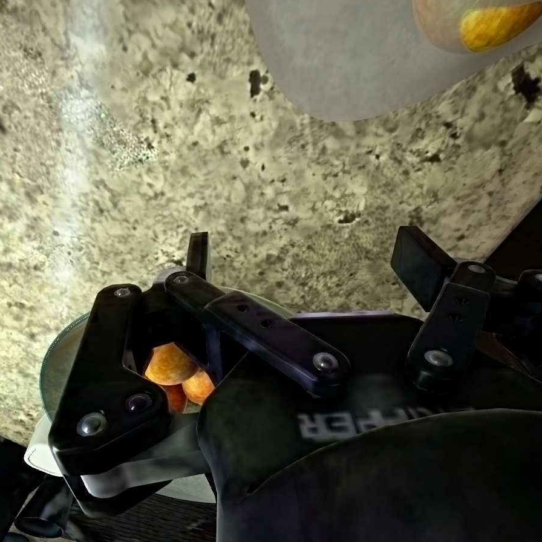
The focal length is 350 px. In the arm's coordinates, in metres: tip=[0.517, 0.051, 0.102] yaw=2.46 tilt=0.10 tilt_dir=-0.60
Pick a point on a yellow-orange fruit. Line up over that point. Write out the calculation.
Yellow-orange fruit: at (477, 25)
Where the gripper would land: (283, 165)
Gap right in the picture ~ 0.094 m
Gap up in the picture ~ 0.087 m
Picture right, in the arm's axes = (cos(yaw), sin(yaw)) = (cos(2.46), sin(2.46)) = (-0.777, 0.630)
Picture up, in the arm's axes = (-sin(yaw), cos(yaw)) = (-0.630, -0.777)
Move = gap right * picture right + gap up * picture up = 0.094 * (-0.777, 0.630) + 0.087 * (-0.630, -0.777) = (-0.128, -0.008) m
New position = tip + move = (0.517, 0.051) + (-0.128, -0.008) = (0.389, 0.043) m
Distance to move = sqrt((-0.128)**2 + (-0.008)**2) = 0.128 m
Already lined up (within 0.02 m)? 0.128 >= 0.02, so no
